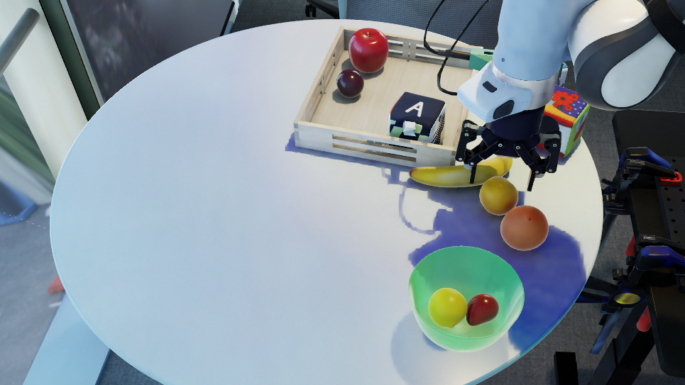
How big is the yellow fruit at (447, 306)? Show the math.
Real span ≈ 5.5 cm
Opposite edges: (447, 288), (447, 328)
Span in pixels = 328 - 288 = 40 px
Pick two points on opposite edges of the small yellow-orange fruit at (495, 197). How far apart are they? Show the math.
Real span ≈ 5.7 cm
Opposite edges: (485, 209), (511, 182)
Span in pixels = sqrt((511 - 485)^2 + (209 - 182)^2) = 37 px
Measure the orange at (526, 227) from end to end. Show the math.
Real span ≈ 6.9 cm
Opposite edges: (500, 227), (548, 227)
Span in pixels = 548 - 500 = 48 px
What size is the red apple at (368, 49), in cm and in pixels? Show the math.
Real span ≈ 8.1 cm
Opposite edges: (368, 27), (368, 72)
Span in pixels = 72 - 27 = 45 px
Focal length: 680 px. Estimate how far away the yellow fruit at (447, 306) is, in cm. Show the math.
Depth = focal length * real span / span in pixels = 680 * 5.5 / 40 = 93.5 cm
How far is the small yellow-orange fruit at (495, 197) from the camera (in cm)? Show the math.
Depth = focal length * real span / span in pixels = 680 * 5.7 / 37 = 104.8 cm
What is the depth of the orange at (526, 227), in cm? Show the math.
Depth = focal length * real span / span in pixels = 680 * 6.9 / 48 = 97.8 cm
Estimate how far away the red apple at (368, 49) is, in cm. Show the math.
Depth = focal length * real span / span in pixels = 680 * 8.1 / 45 = 122.4 cm
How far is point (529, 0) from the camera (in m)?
0.782
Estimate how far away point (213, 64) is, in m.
1.333
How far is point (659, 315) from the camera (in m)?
1.057
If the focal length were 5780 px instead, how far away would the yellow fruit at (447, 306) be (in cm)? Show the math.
Depth = focal length * real span / span in pixels = 5780 * 5.5 / 40 = 794.8 cm
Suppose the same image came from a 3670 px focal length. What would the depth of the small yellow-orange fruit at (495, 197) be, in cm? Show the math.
Depth = focal length * real span / span in pixels = 3670 * 5.7 / 37 = 565.4 cm
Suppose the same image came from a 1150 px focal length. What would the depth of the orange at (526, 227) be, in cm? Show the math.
Depth = focal length * real span / span in pixels = 1150 * 6.9 / 48 = 165.3 cm
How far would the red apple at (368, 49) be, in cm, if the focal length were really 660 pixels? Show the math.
Depth = focal length * real span / span in pixels = 660 * 8.1 / 45 = 118.8 cm
